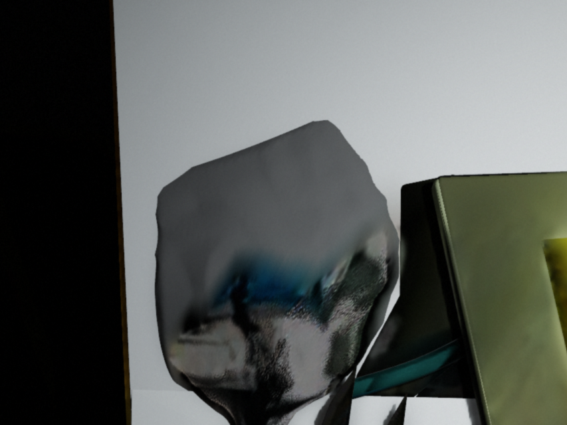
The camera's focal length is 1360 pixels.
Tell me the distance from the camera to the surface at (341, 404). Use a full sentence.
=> The estimated depth of the surface at (341, 404) from the camera is 39.9 cm.
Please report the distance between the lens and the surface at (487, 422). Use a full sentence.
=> The surface at (487, 422) sits 39.8 cm from the camera.
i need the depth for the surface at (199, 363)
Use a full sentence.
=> From the viewpoint of this photo, the surface at (199, 363) is 40.4 cm away.
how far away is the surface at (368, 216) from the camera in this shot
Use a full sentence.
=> The z-distance from the camera to the surface at (368, 216) is 42.9 cm.
